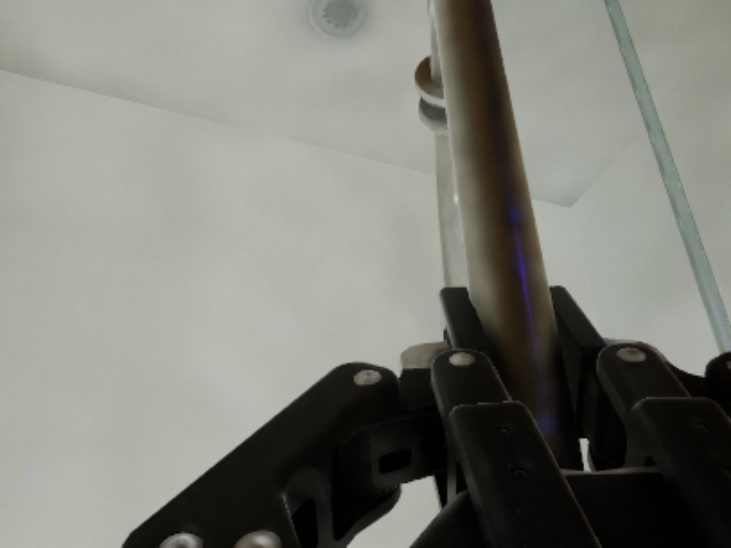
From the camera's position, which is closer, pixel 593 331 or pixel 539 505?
pixel 539 505

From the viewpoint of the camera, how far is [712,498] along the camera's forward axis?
83mm

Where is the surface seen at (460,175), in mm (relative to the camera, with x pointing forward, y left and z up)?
(175, -25, 26)

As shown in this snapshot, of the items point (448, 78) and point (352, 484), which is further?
point (448, 78)

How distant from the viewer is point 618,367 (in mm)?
122

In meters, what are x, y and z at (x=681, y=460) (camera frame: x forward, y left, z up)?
(0.090, -0.043, -0.025)

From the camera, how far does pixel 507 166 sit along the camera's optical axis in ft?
0.558

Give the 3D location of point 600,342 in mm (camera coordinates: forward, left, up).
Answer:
(137, -48, -14)

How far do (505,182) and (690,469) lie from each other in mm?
93

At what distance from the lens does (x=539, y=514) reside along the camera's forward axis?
8.1cm

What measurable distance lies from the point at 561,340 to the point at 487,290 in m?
0.020

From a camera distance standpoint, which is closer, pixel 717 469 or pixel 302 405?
pixel 717 469

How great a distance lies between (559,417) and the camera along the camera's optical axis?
13.3 cm

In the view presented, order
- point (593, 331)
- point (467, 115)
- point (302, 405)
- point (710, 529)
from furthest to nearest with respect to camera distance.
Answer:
1. point (467, 115)
2. point (593, 331)
3. point (302, 405)
4. point (710, 529)

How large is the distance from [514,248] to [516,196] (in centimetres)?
1.6

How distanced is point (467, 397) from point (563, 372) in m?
0.037

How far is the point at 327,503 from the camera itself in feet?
0.356

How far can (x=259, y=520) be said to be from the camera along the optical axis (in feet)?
0.289

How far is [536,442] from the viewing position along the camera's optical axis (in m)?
0.094

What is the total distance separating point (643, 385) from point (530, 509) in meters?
0.045

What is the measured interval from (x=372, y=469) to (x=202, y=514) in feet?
0.130

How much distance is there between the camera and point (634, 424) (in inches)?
4.21

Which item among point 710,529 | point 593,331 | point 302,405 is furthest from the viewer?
point 593,331
